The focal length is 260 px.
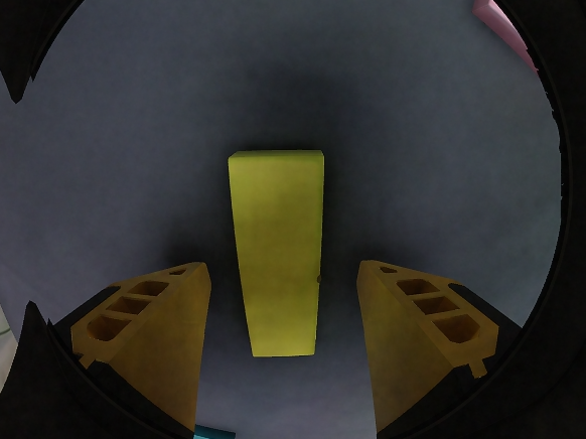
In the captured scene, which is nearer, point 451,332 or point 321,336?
point 451,332

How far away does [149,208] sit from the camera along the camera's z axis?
96 millimetres

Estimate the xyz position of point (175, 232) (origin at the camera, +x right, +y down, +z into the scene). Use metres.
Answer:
(-0.048, 0.005, 0.100)

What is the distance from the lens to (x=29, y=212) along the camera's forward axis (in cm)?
9.4

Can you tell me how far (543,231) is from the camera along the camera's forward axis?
10.5 cm

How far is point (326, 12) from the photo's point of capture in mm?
69

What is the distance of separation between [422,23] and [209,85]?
3.17 inches

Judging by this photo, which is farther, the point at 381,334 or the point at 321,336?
the point at 321,336

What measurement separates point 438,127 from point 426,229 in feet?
0.140

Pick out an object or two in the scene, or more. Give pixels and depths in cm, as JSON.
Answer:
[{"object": "yellow long block", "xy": [274, 223], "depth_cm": 8.6}]

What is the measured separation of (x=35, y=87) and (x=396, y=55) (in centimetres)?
15.8

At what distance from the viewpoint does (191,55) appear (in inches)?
2.90

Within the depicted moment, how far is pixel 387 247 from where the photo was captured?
0.343 ft

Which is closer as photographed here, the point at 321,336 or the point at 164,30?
the point at 164,30

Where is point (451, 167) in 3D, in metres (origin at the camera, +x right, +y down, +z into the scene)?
(0.064, -0.021, 0.091)

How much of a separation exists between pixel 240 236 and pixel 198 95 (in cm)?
5.1

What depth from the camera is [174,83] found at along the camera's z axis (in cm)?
7.7

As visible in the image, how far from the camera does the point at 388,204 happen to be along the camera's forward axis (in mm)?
97
